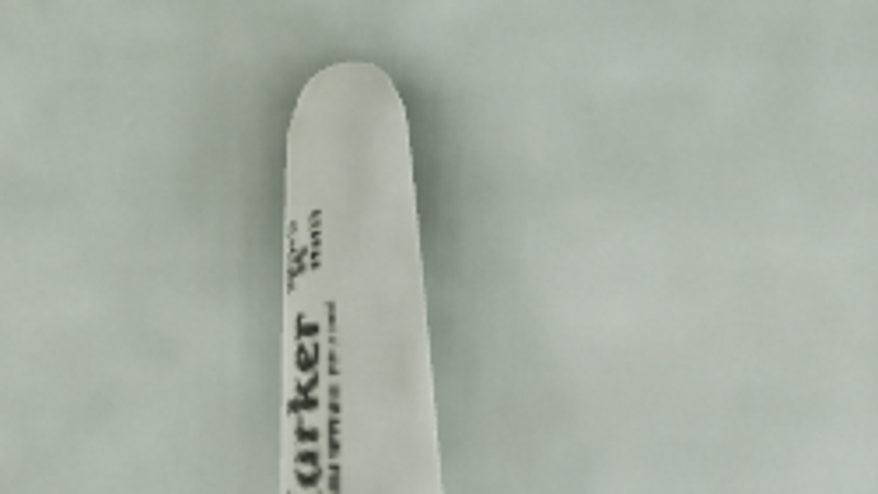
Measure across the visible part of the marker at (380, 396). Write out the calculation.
Actual size ≈ 1.7 cm
Endpoints: (284, 399), (433, 395)
Size in pixels = sqrt((433 - 284)^2 + (399 - 395)^2) = 149 px
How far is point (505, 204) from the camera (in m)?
0.13
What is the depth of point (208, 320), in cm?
13.0
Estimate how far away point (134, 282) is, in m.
0.13
